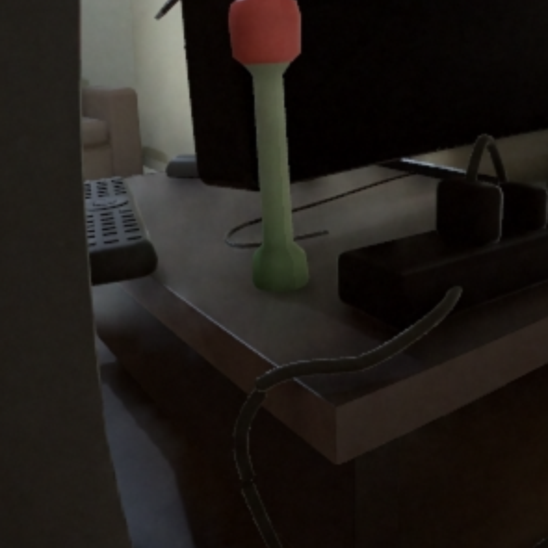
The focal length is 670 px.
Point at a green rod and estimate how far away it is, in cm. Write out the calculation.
Pixel: (270, 272)
Endpoints: (273, 63), (281, 291)
Apparent span = √((281 - 273)² + (291 - 63)²) = 228 px
Actual span ≈ 10.3 cm
Depth = focal length · actual span / apparent span = 670 · 10.3 / 228 = 30.3 cm
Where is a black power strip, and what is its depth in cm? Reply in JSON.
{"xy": [478, 251], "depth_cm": 27.5}
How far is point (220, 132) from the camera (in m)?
0.33
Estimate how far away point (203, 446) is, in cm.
39.7
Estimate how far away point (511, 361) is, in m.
0.26
